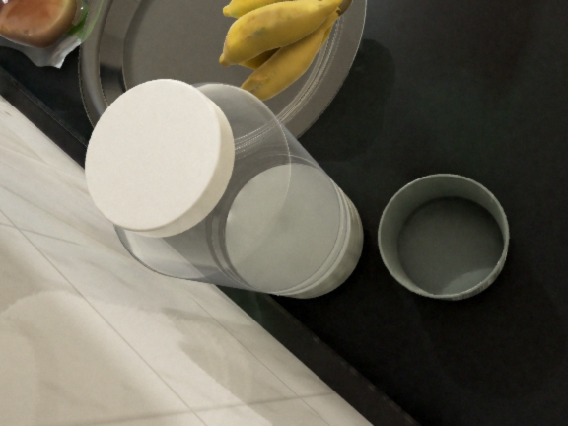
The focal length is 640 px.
The clear plastic container at (304, 222) appears at a camera distance of 16.7 inches.
Straight-line distance, the surface at (375, 304) to the clear plastic container at (304, 222): 7.3 inches.
The surface at (409, 8) is at a depth of 24.8 inches.
The surface at (275, 370) appears at a camera distance of 19.0 inches.
In camera coordinates, the surface at (442, 178) has a depth of 20.8 inches.
Comparing the surface at (122, 224) and the surface at (375, 304), the more distant object is the surface at (375, 304).
The distance from the camera to the surface at (86, 423) is 9.4 inches.
